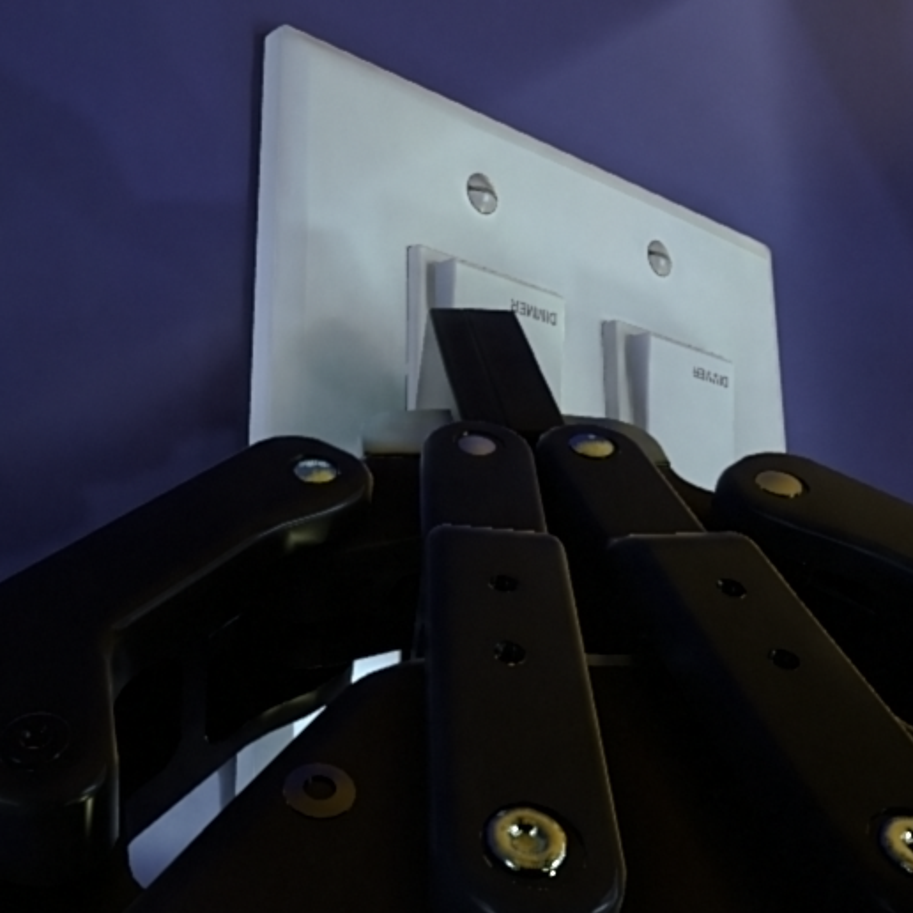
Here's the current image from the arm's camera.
Query: For the fingers to point straight at the spot at (x=832, y=25), how much horizontal and vertical travel is needed?
Result: To line the gripper up with the spot at (x=832, y=25), it should move 11.3 cm right and 1.8 cm up.
Query: With 7 cm more along my pointing direction, would I still be short of the spot at (x=832, y=25)? Answer yes or no.
Result: yes
